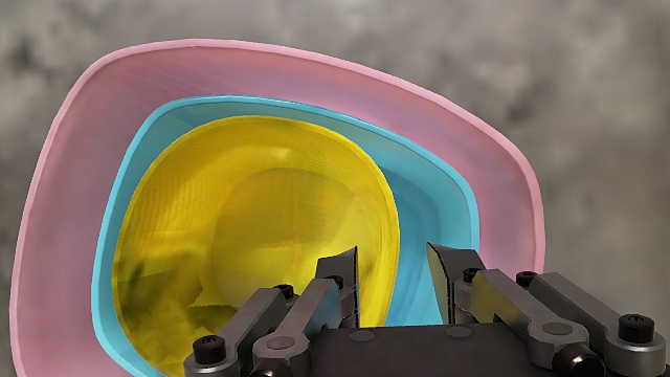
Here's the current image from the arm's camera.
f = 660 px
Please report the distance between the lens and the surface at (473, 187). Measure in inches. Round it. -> 11
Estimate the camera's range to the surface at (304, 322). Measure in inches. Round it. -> 5
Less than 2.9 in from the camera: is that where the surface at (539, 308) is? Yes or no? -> no
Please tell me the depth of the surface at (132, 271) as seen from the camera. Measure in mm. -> 246
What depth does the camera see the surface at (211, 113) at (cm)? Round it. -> 25
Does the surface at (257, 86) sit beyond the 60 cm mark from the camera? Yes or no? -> no
